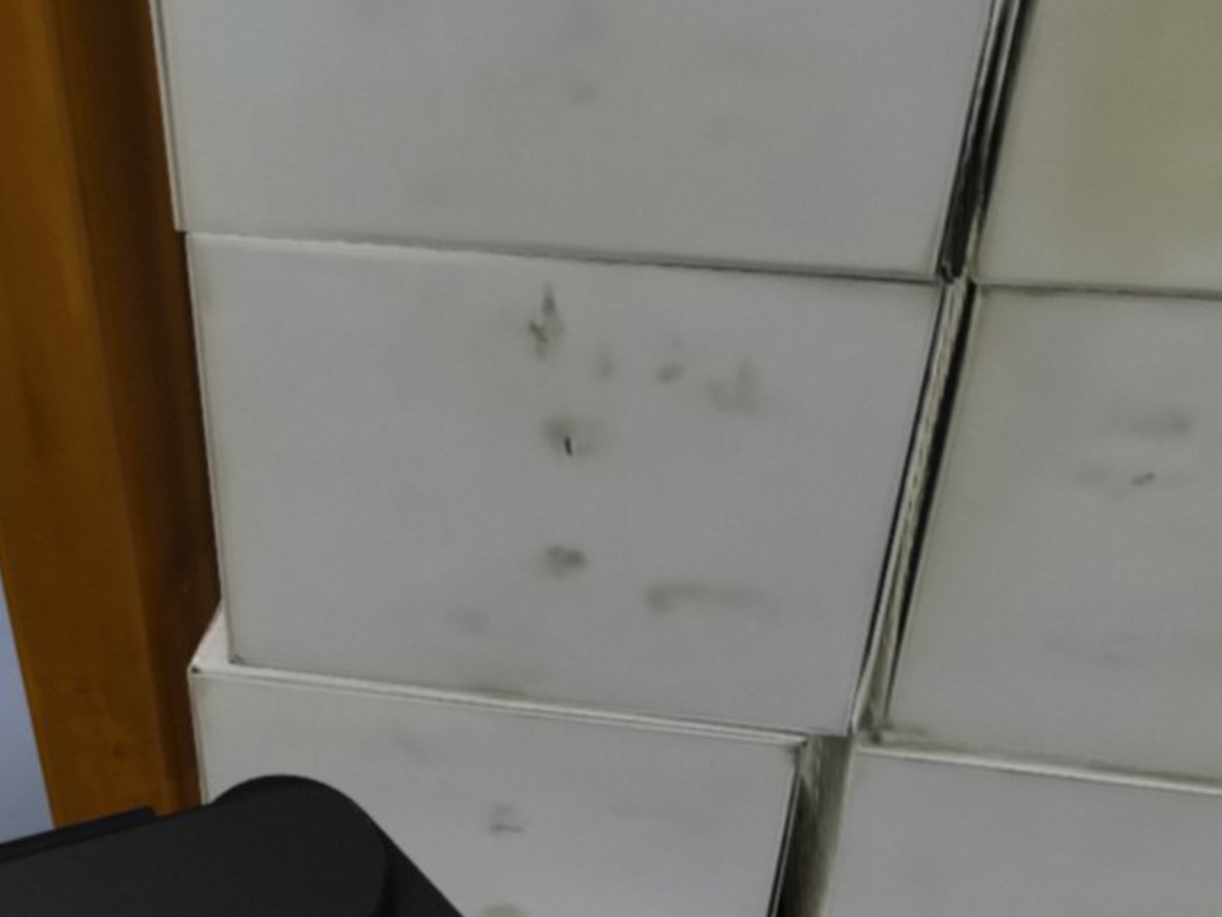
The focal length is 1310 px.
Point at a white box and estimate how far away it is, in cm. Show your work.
Position in the image: (500, 396)
Edge pixels: (208, 471), (909, 499)
Span in the image = √((909 - 208)² + (499 - 471)²) = 702 px
True span ≈ 28.6 cm
Depth = focal length · true span / span in the image = 1310 · 28.6 / 702 = 53.4 cm
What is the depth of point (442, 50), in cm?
45.6
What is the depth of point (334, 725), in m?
0.617
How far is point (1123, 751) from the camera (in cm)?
55.2
